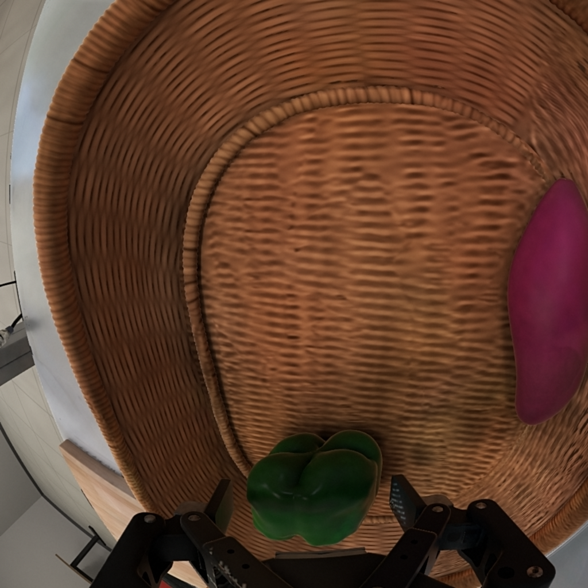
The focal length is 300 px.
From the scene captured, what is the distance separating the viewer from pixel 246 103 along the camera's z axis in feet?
0.368

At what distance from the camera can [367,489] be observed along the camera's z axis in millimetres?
116

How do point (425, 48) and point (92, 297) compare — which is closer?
point (425, 48)

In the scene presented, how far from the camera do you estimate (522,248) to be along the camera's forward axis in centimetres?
9.5

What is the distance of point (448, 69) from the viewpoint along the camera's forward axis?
0.085 m

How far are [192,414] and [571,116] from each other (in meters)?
0.252

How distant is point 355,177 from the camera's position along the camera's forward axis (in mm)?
117

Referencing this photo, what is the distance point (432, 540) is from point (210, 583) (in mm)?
81

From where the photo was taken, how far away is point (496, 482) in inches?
5.69

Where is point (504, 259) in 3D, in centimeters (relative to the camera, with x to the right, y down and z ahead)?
(9.1, -1.5, 10.9)

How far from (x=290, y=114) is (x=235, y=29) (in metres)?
0.045

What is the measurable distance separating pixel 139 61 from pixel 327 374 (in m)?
0.160

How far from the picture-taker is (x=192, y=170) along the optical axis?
0.132 metres

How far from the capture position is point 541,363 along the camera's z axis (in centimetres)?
9.1

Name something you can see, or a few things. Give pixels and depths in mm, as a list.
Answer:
- green bell pepper (327, 494): 107 mm

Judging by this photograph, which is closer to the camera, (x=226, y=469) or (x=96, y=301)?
(x=96, y=301)

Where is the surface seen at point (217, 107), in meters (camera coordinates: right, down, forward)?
(-0.033, -0.080, 0.110)

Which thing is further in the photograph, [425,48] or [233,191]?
[233,191]
